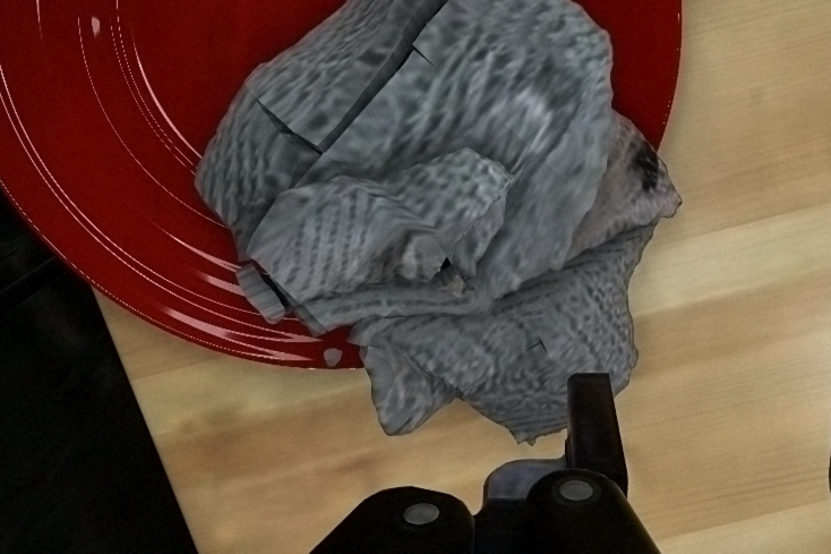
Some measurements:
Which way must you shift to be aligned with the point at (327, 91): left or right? Left.
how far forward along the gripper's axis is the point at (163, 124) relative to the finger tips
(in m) ~0.210 m.
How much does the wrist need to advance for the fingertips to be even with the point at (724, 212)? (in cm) ~21.7 cm.
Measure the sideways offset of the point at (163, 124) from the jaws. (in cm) Left by 17.8 cm.
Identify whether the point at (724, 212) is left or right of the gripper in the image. Right.
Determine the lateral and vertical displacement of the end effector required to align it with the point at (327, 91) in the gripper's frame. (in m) Left by 0.100 m / up by 0.040 m.
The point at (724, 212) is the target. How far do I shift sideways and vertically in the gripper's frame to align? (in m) Right by 0.041 m / down by 0.016 m.
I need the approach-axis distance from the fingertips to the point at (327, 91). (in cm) ~14.9 cm.
